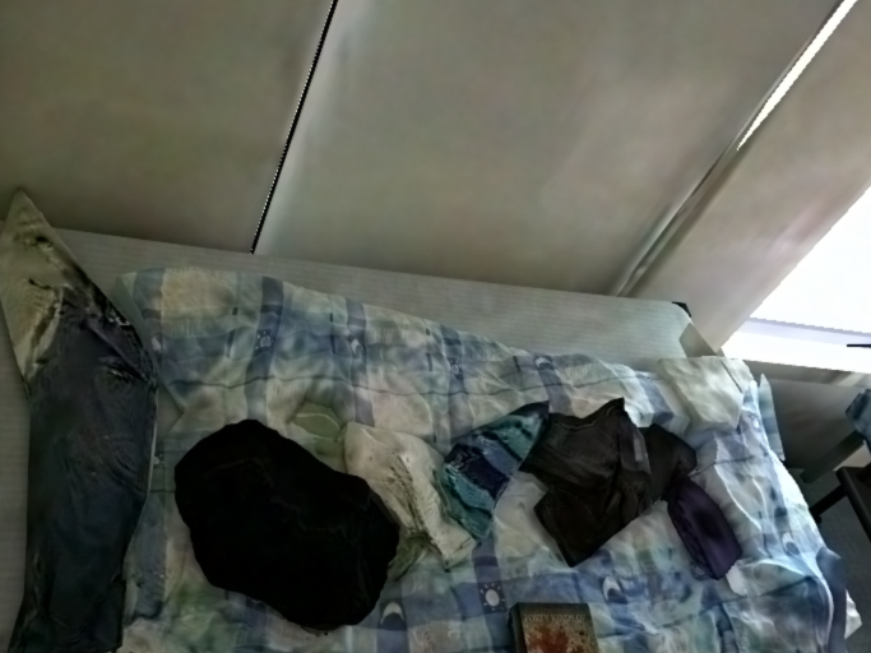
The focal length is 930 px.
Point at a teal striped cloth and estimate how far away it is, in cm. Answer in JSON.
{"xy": [486, 449], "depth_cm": 214.4}
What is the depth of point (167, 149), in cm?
218.8
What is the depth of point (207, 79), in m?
2.061
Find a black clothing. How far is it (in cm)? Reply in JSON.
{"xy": [292, 518], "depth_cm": 179.9}
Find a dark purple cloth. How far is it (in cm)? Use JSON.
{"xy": [694, 514], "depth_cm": 227.3}
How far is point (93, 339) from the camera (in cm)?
194.0
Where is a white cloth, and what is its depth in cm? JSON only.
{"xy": [394, 478], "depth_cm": 198.3}
